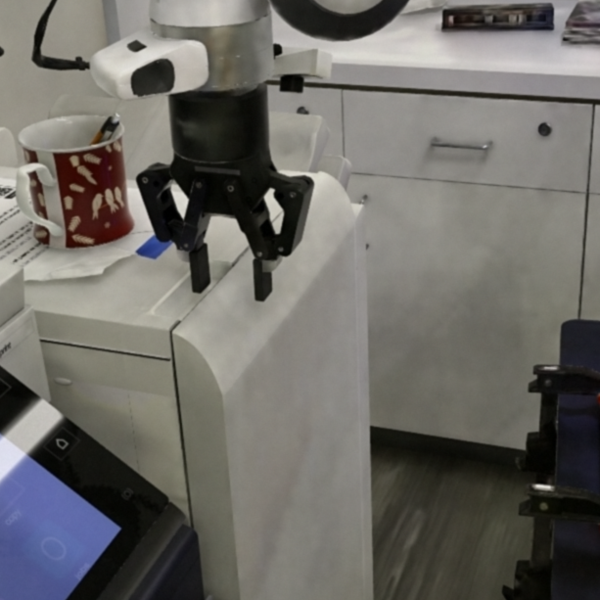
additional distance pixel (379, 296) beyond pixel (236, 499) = 126.0 cm
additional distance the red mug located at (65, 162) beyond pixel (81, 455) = 24.3 cm
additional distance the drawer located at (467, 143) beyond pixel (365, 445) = 65.7 cm
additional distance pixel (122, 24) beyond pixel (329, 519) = 94.2 cm
